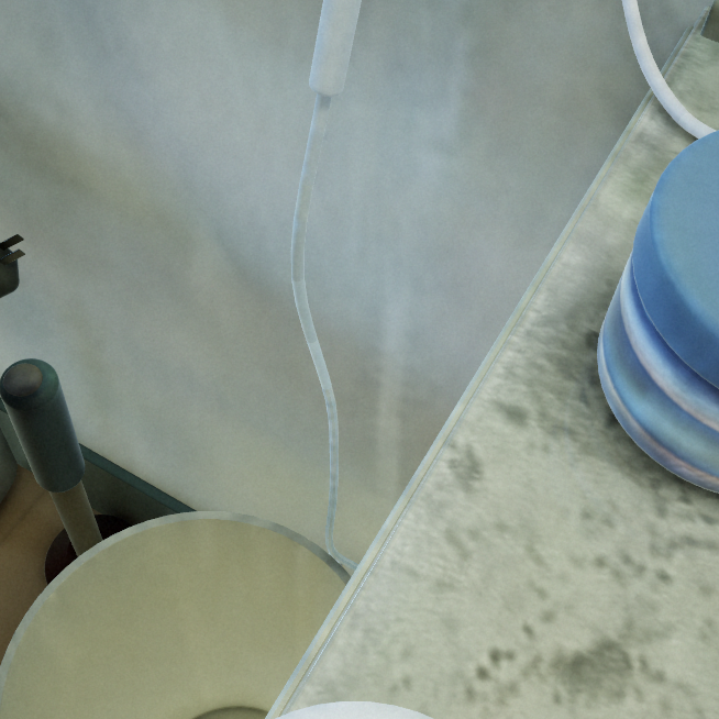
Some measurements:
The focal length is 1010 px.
**Question:** Camera distance of the plunger @ (51, 469)?
**Answer:** ~845 mm

**Question:** camera to the spot at (58, 65) distance pls
**Answer:** ~556 mm

**Question:** Let me know the depth of the spot at (600, 549).
**Answer:** ~224 mm

**Question:** How far away does the spot at (710, 493) sit from the point where this was shot?
**Answer:** ~232 mm

**Question:** More than 110 mm between the camera and the spot at (396, 693)?
**Answer:** Yes

**Question:** Can you tell if the spot at (89, 29) is more than 210 mm away from the camera?
**Answer:** Yes

